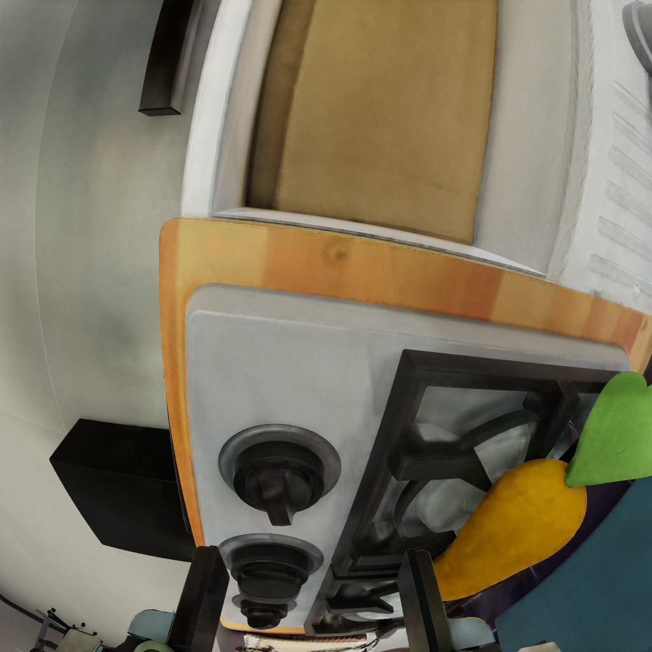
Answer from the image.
Operator: How far does the toy carrot at column 552, row 492 lie from the point of view of this shot, in cm? Just the number.
Robot: 8.6
Operator: How far off is the stove knob at column 265, row 582 from whoever took this picture, in cm? Just the number.
Robot: 13.5
Operator: Tell me how far into the scene point column 516, row 440 sits, measured from the camera. Use cm. Just the number.
Robot: 12.1
Operator: What's the 3D distance the stove knob at column 265, row 582 to point column 296, row 67, in cm? Just the number.
Robot: 27.6
Operator: Say the depth of point column 506, row 134. Use cm. Just the number.
Robot: 16.5
Operator: farther from camera: point column 439, row 170 than point column 263, row 321? Answer yes or no.
Robot: yes
Operator: Distance of point column 296, row 67 from the lens, in cm? Just the number.
Robot: 14.4
